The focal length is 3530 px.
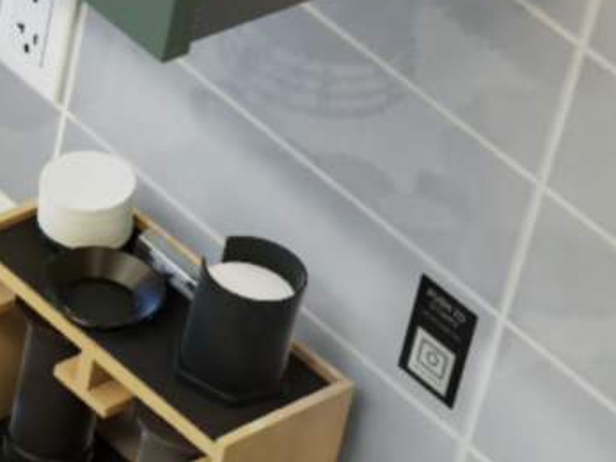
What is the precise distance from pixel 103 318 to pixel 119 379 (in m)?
0.05

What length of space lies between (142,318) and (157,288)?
0.04 meters

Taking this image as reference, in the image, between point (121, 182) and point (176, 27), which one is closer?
point (176, 27)

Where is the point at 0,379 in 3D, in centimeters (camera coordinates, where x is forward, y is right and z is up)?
(242.5, -21.1, -10.2)

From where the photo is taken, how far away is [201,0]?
178.2cm

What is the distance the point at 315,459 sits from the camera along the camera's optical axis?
2272mm

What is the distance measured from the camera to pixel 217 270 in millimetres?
2228

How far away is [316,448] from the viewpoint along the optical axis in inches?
89.21

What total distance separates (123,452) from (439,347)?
326mm

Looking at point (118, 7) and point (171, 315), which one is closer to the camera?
point (118, 7)

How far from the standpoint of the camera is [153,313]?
2253 mm

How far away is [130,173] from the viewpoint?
231.7cm

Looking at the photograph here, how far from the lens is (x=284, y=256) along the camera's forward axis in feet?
7.32

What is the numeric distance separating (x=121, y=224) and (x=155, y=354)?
10.5 centimetres

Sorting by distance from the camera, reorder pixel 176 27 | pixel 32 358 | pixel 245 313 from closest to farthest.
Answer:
pixel 176 27 → pixel 245 313 → pixel 32 358

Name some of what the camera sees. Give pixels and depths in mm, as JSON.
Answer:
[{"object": "black flared ring", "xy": [96, 260], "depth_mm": 2296}, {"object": "black canister", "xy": [215, 349], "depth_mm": 2205}]

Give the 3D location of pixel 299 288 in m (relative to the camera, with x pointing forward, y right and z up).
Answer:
(2.222, -0.006, -0.036)

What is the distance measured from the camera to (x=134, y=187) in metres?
2.31
